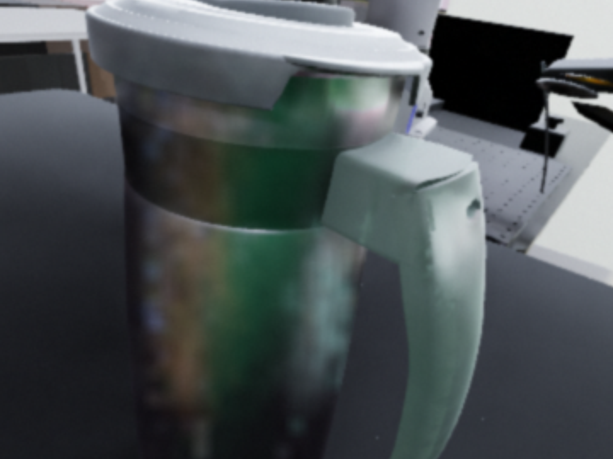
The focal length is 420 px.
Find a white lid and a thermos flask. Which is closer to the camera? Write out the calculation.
White lid: pixel (174, 45), depth ~ 7.6 cm
Thermos flask: pixel (220, 238), depth ~ 10.2 cm
Comparison: 7.6 < 10.2
Closer: white lid
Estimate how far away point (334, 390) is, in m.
0.157
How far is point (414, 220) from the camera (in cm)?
9.0
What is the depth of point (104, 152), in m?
0.641
